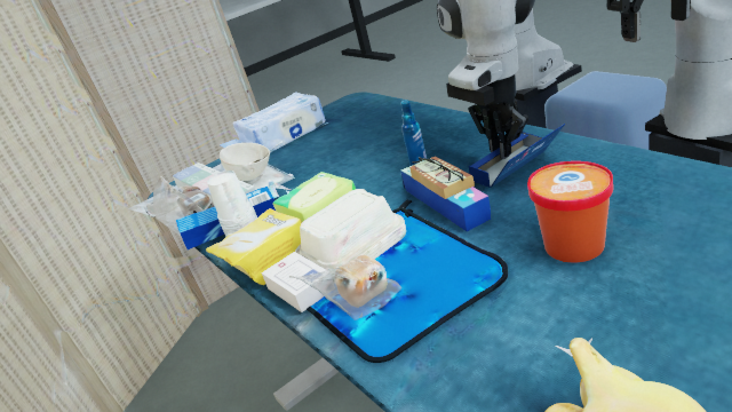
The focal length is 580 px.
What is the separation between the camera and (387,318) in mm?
850

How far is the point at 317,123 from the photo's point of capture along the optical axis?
1.575 m

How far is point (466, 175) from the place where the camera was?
40.14 inches

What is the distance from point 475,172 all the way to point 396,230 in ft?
0.704

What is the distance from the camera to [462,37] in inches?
40.91

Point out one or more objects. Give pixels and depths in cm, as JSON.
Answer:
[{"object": "open box", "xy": [490, 174], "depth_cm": 112.8}, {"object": "cookie box", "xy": [475, 213], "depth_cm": 98.9}, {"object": "flat blue rectangle", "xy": [428, 250], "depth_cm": 97.2}]

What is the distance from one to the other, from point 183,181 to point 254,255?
18.55 inches

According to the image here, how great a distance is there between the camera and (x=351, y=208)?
1.001 metres

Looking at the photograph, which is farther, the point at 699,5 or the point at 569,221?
the point at 699,5

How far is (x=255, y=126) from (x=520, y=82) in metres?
0.675

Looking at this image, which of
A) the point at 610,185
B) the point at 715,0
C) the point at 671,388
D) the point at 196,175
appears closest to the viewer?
the point at 671,388

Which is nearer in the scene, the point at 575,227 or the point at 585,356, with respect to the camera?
the point at 585,356

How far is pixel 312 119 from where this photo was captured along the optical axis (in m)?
1.563

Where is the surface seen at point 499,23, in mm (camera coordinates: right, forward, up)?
(223, 967, 305)

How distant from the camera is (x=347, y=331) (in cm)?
84.8

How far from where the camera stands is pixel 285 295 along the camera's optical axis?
3.055ft

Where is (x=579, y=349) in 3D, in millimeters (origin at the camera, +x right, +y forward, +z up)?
(211, 572, -142)

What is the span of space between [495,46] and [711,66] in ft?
1.225
